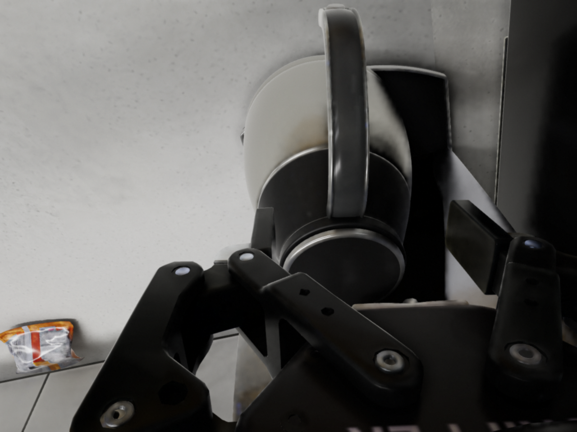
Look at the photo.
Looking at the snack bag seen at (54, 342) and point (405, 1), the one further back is the snack bag seen at (54, 342).
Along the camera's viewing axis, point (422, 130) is 40.4 centimeters out.
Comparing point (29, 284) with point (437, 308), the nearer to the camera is point (437, 308).
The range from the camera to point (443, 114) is 39.3 centimeters.
